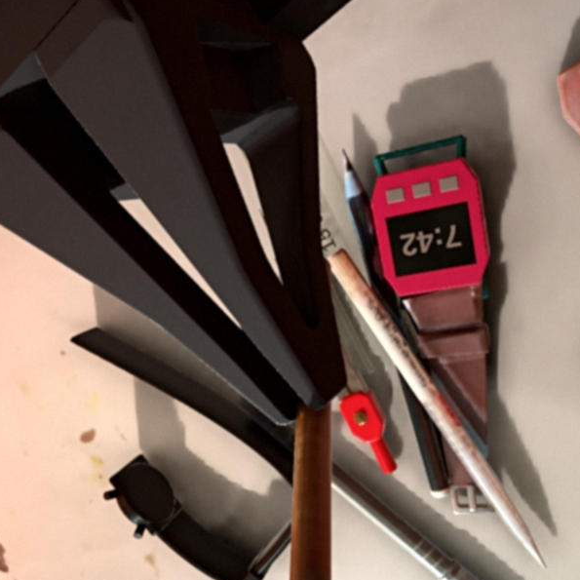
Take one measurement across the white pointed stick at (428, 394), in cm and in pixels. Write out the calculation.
True size ~ 14.8 cm
Endpoints: (333, 252), (544, 568)
Apparent size = sqrt((544 - 333)**2 + (568 - 252)**2) = 380 px
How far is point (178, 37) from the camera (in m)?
0.102
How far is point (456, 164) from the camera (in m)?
0.211
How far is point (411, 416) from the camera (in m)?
0.251
